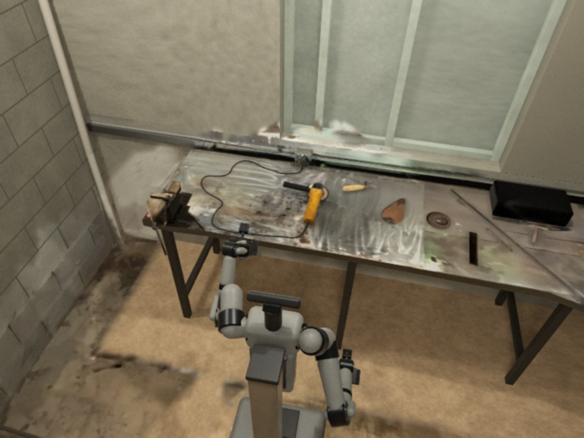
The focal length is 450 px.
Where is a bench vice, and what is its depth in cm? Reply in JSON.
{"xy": [170, 209], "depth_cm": 230.8}
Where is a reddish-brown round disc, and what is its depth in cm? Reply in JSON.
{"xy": [442, 219], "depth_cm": 239.9}
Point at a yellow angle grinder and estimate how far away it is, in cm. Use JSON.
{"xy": [315, 190], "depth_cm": 241.5}
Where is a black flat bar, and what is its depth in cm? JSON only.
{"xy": [475, 256], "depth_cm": 221.1}
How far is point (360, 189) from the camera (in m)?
2.556
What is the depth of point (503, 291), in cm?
305.2
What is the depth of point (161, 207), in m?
2.208
